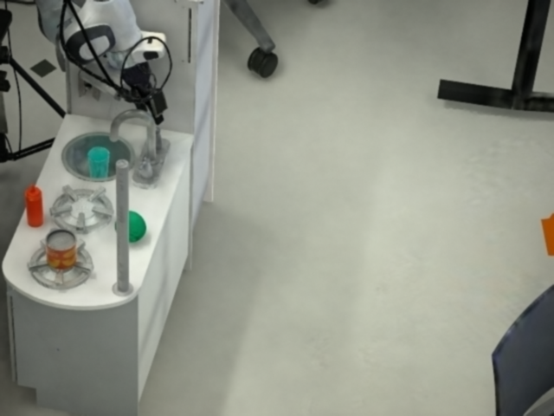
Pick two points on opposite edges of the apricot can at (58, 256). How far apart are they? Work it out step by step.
True size ~ 6.4 cm
Opposite edges: (46, 257), (77, 256)
Size in pixels = sqrt((77 - 46)**2 + (257 - 256)**2) = 31 px
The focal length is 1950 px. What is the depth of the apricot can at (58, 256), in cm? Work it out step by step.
Distance from the camera = focal length * true size / size in pixels = 1950 * 6.4 / 31 = 402.6 cm
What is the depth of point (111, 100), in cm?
440.9
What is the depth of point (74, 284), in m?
4.059
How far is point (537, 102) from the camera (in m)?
5.181
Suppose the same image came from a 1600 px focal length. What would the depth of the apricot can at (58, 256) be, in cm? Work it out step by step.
Distance from the camera = focal length * true size / size in pixels = 1600 * 6.4 / 31 = 330.3 cm
